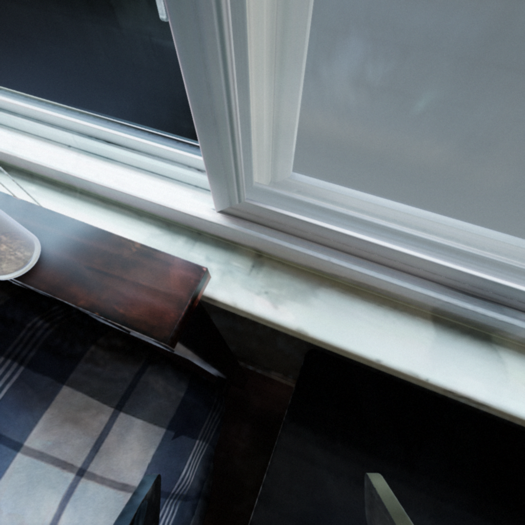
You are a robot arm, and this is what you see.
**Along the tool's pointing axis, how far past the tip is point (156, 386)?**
~307 mm

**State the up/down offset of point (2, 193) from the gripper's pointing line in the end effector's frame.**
up by 172 mm

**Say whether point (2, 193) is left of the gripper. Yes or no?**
yes

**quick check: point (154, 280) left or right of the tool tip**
left

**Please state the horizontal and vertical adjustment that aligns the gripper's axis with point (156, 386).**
left by 159 mm, down by 58 mm

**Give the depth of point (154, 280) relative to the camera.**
~221 mm

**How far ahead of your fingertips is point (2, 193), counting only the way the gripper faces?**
~109 mm

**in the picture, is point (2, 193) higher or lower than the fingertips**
higher

